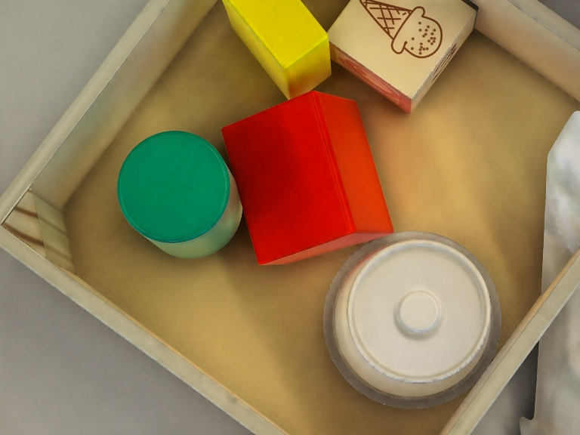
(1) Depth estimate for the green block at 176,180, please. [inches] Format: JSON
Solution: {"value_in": 21.0}
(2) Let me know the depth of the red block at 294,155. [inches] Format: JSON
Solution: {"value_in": 22.1}
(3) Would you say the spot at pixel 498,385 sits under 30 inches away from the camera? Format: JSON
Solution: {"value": true}
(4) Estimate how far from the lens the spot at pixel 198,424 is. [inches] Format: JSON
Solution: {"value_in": 23.3}
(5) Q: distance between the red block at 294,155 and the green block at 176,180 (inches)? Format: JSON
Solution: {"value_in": 1.6}
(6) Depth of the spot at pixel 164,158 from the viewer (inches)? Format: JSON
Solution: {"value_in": 21.0}
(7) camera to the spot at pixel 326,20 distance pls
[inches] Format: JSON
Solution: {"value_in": 23.5}
